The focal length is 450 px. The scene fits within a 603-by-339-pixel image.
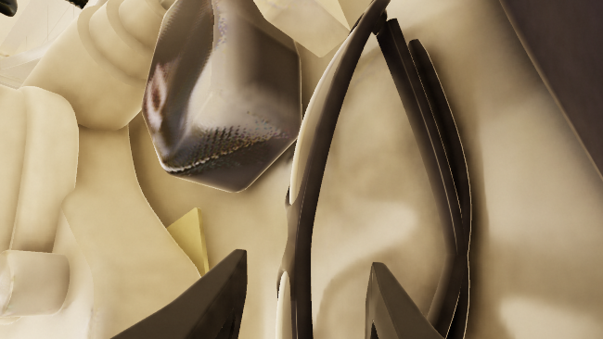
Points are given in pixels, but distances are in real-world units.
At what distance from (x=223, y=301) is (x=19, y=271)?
10.3 centimetres

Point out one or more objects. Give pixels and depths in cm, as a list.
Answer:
- black sunglasses [440, 120]: 13.0 cm

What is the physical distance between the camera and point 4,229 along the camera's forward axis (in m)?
0.178

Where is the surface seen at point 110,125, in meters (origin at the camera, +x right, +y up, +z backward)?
(-0.100, 0.023, -0.238)

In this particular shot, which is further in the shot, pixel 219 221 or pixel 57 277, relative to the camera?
pixel 219 221

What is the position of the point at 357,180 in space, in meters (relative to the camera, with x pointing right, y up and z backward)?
(0.019, -0.004, -0.153)

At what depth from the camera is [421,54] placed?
0.456 ft

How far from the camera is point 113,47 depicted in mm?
209

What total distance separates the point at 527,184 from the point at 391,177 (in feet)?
0.134

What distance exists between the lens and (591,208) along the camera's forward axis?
10.7cm

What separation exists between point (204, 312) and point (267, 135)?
92 mm

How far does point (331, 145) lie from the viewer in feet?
0.535

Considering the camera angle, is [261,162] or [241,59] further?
[261,162]

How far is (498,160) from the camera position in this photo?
124mm

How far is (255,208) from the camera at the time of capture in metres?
0.182

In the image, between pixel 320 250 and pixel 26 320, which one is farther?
pixel 26 320

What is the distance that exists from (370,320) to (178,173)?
90 mm

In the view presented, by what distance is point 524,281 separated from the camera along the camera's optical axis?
113 mm
